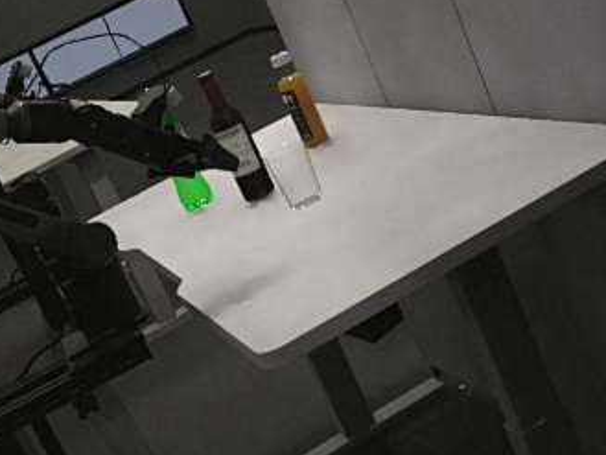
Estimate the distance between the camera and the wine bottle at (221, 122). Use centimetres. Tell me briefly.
Depth: 191 centimeters.
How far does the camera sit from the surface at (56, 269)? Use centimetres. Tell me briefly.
Around 203 centimeters.
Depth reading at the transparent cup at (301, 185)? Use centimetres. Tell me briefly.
Close to 176 centimeters.
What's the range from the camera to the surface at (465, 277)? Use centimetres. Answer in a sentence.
The depth is 148 centimeters.
